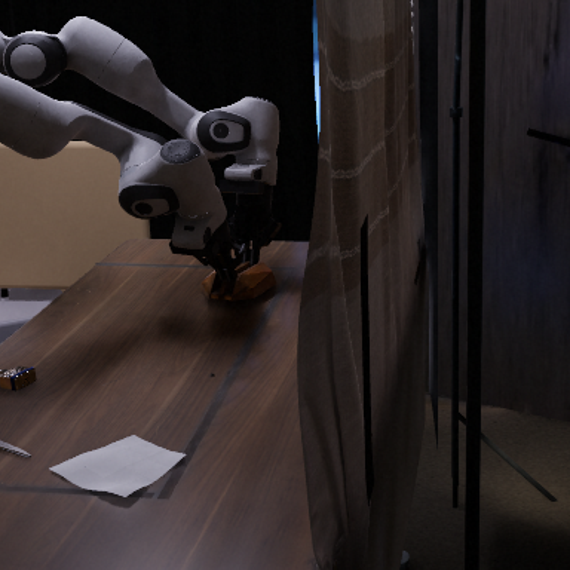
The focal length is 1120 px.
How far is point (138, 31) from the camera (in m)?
3.781
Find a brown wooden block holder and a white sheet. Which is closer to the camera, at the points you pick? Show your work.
Brown wooden block holder: pixel (264, 279), depth ≈ 230.8 cm
White sheet: pixel (106, 463), depth ≈ 161.2 cm
Comparison: 161.2 < 230.8
Closer: white sheet
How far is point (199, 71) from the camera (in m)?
3.796
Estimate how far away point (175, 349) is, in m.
2.048
